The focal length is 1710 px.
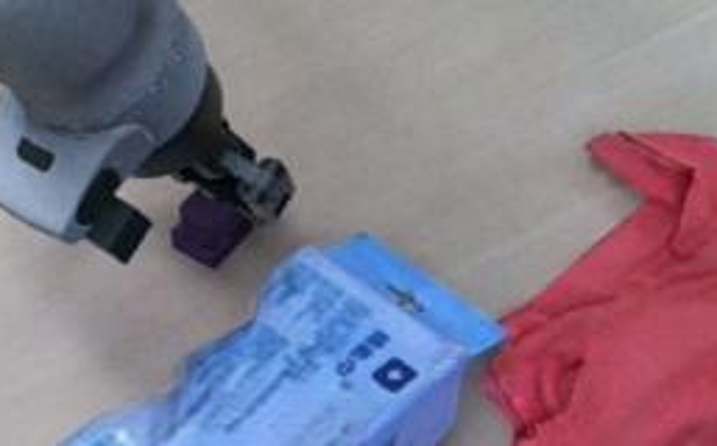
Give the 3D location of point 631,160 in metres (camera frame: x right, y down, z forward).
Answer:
(0.164, -0.037, 1.054)

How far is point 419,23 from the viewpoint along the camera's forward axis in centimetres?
115.1

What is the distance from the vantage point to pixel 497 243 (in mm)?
1022

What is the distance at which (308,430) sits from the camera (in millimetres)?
837

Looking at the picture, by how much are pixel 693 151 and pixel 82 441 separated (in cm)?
43.3

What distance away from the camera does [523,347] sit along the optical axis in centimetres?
95.5

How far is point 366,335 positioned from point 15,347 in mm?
210

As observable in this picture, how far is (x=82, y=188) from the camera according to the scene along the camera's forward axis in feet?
2.63

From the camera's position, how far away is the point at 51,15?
700 millimetres

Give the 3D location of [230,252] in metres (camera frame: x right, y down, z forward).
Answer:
(-0.075, 0.017, 1.003)

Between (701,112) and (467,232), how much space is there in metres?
0.19

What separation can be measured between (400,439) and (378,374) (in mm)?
37

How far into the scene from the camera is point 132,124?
797mm

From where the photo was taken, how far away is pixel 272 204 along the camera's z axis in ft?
2.98

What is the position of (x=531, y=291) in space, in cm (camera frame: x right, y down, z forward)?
(9.9, 4.0, 99.8)

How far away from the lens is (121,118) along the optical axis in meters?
0.79
